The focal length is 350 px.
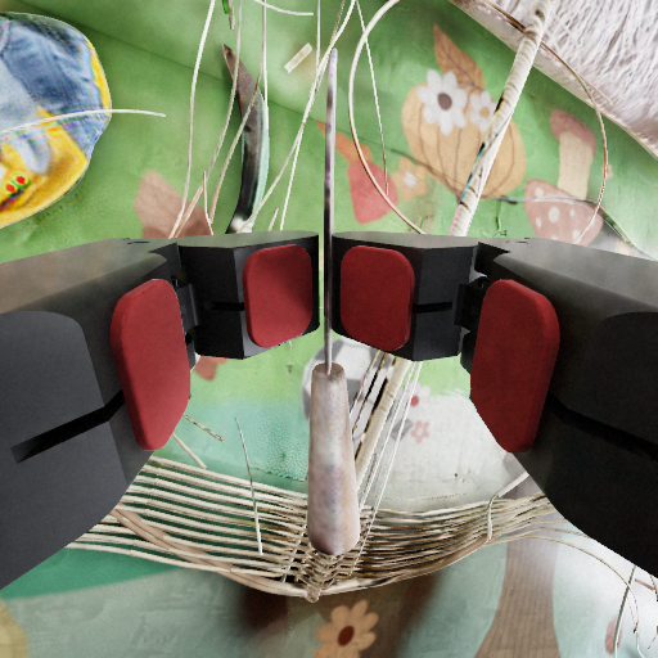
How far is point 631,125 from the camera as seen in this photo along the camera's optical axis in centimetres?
31.9

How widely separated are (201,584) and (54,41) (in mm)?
316

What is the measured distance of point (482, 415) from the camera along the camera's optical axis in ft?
0.28

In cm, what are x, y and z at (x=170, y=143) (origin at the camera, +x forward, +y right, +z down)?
(20.8, -9.4, -11.0)

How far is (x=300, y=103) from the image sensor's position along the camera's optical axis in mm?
233

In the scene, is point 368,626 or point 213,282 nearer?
point 213,282

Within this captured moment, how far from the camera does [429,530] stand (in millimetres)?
302

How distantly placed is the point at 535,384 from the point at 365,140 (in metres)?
0.24

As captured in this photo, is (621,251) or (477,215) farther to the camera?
(621,251)

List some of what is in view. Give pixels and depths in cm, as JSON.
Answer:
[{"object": "knife", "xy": [336, 523], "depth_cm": 16.1}]

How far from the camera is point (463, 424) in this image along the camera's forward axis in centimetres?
30.8

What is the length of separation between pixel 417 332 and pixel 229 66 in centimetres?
20.8

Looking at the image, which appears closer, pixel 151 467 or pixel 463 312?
pixel 463 312

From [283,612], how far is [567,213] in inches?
16.53

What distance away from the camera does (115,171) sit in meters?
0.20

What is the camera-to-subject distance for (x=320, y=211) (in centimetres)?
24.5

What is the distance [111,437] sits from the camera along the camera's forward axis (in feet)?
0.20

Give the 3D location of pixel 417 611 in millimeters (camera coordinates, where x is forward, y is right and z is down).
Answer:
(303, 76, 244)
